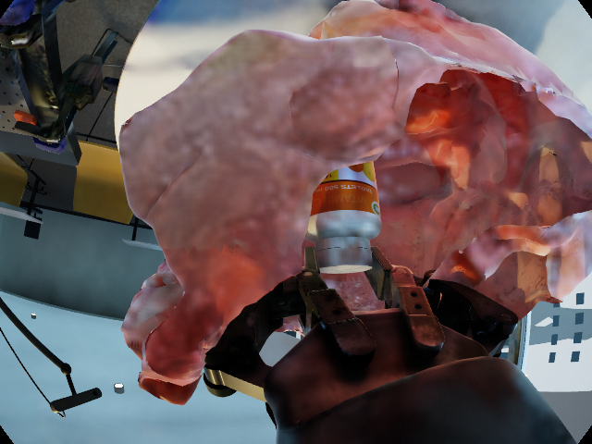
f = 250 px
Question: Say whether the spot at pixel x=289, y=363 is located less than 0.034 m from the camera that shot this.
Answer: no

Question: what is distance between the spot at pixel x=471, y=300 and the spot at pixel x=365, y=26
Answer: roughly 0.126 m

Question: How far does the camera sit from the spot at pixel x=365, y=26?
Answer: roughly 0.071 m

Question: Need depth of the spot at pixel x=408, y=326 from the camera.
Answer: roughly 0.076 m

